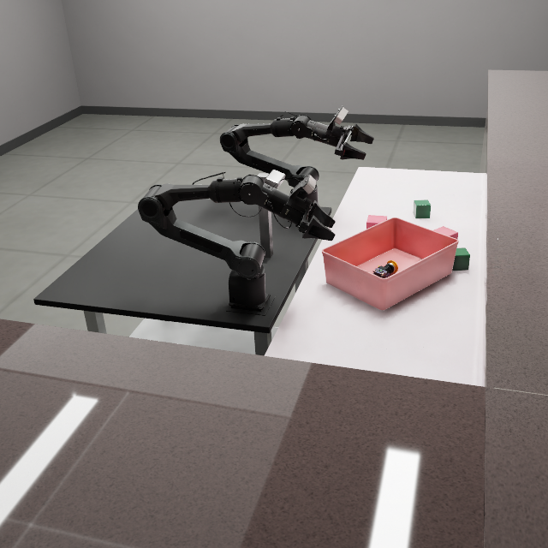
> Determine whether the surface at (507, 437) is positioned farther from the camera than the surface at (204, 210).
No
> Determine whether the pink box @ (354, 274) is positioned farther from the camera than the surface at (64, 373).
Yes
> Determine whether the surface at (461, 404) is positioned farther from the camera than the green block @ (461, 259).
No
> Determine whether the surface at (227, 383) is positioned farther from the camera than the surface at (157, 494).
Yes
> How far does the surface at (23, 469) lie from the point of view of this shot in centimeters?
112cm
